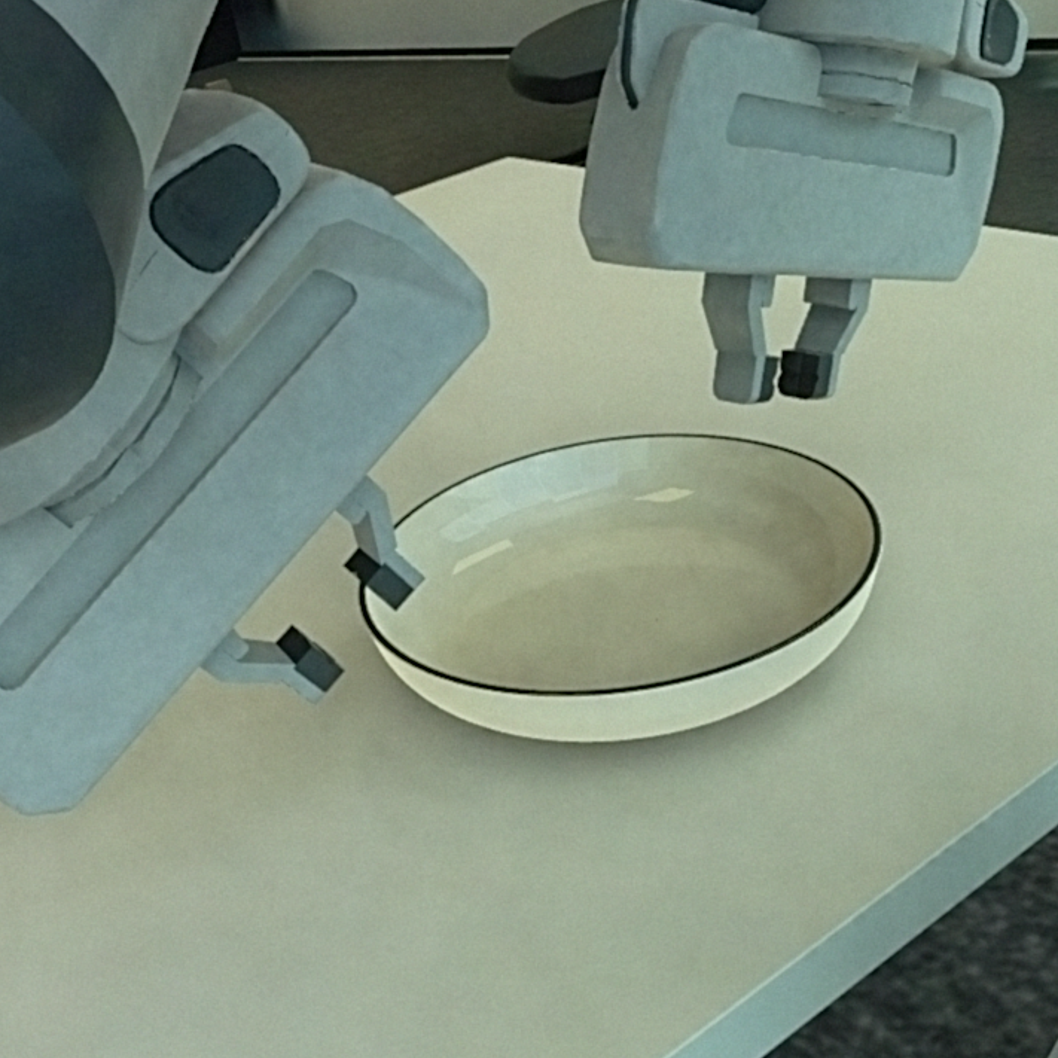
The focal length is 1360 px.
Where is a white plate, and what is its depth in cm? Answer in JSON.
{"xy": [633, 536], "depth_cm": 53.7}
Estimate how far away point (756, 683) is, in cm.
40.7
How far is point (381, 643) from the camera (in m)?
0.442
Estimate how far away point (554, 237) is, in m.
0.929
